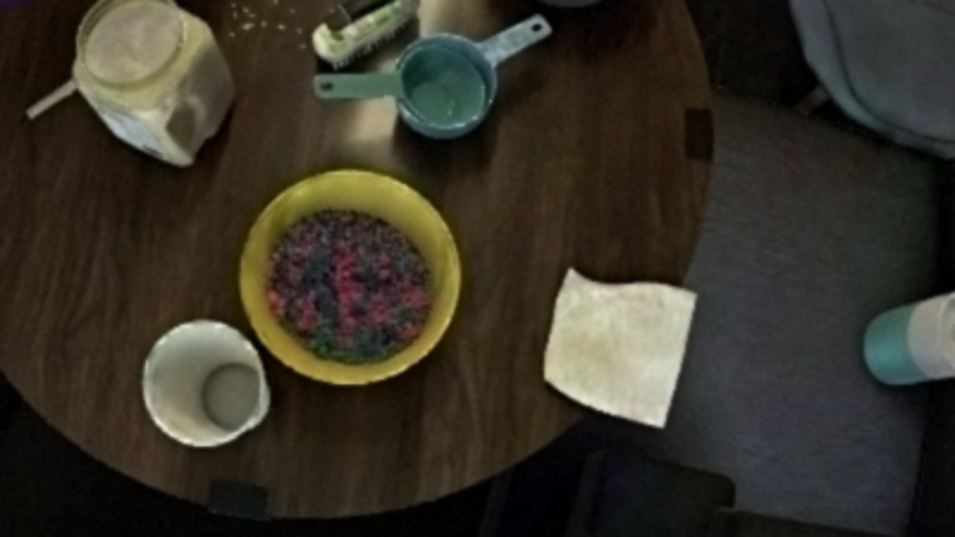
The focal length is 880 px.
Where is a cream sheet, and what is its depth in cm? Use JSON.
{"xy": [633, 330], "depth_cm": 74.7}
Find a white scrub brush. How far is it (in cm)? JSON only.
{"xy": [335, 44], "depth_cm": 78.8}
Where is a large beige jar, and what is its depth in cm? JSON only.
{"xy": [139, 65], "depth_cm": 67.3}
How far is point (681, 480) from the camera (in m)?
1.180
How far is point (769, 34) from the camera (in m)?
2.095
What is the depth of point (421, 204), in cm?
71.2
